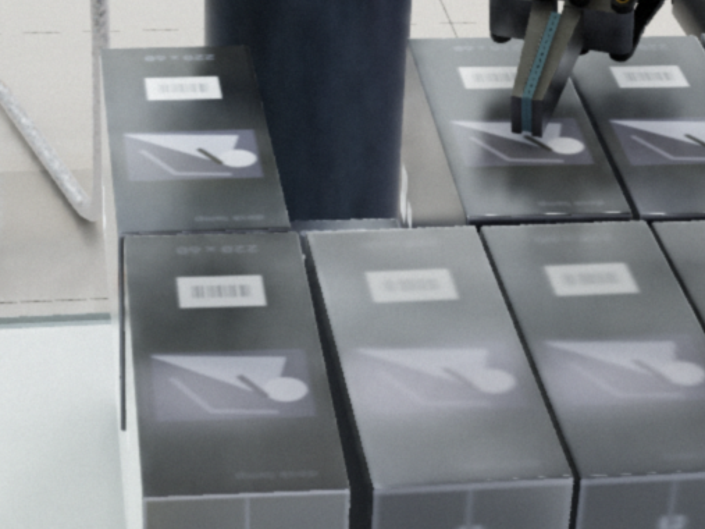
Who is nearer to the camera, the point at [406, 219] or the point at [559, 283]?
The point at [559, 283] is in front.
Which sits further from the lens, the point at [472, 155] or the point at [594, 503]?
The point at [472, 155] is the farther one.
Calculate the distance from the point at [559, 283] to the point at [406, 219].
I'd say 23.2 cm.
Is the point at [684, 96] further away from the camera than the point at [27, 301]?
Nope
What is the distance between the camera and the point at [246, 146]?
Around 103.2 cm.
Distance, the point at [594, 503] to the point at [684, 96]?
It's about 32.7 cm.
